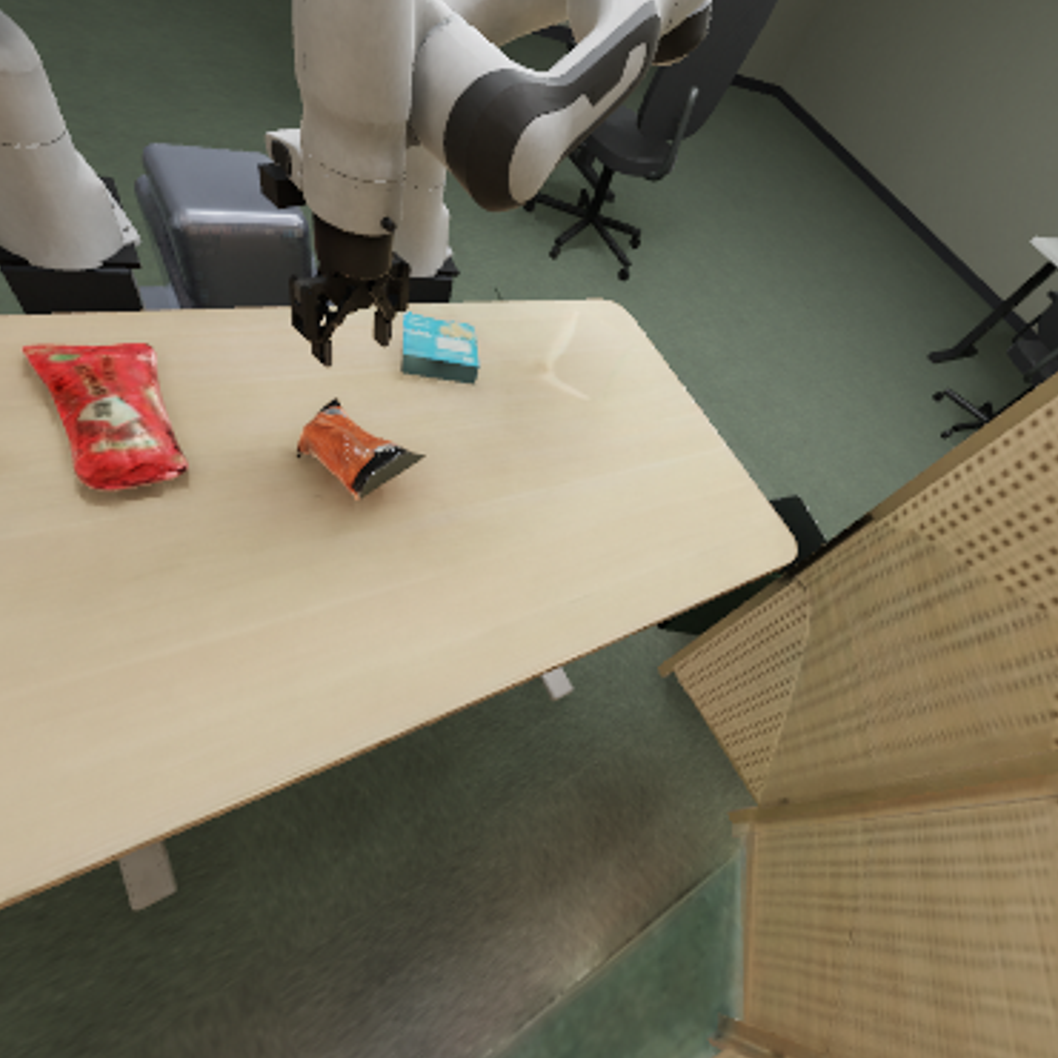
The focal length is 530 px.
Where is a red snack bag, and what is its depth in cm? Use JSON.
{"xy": [121, 387], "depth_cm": 64.5}
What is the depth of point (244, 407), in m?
0.72
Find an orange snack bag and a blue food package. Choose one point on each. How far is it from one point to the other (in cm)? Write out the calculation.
Orange snack bag: at (347, 450), depth ~ 66.3 cm
Blue food package: at (427, 350), depth ~ 83.7 cm
Gap across the image ~ 21.4 cm
Depth gap = 83.7 - 66.3 = 17.4 cm
Total distance = sqrt(gap across the image**2 + depth gap**2) = sqrt(21.4**2 + 17.4**2) = 27.6 cm
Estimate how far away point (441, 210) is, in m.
0.93
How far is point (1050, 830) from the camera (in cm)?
78.5
